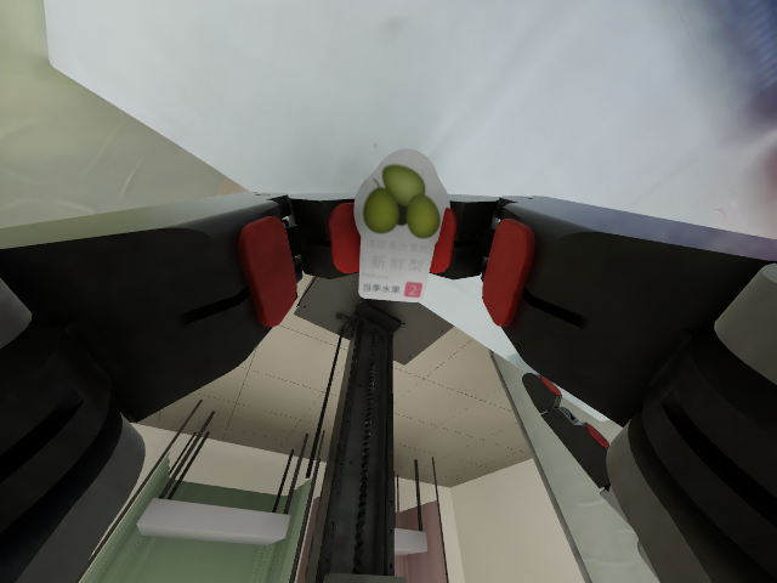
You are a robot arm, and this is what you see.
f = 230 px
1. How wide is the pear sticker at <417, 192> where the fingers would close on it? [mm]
Around 41 mm.
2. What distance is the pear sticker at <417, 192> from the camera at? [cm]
Around 10 cm.
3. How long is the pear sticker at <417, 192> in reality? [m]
Around 0.07 m.
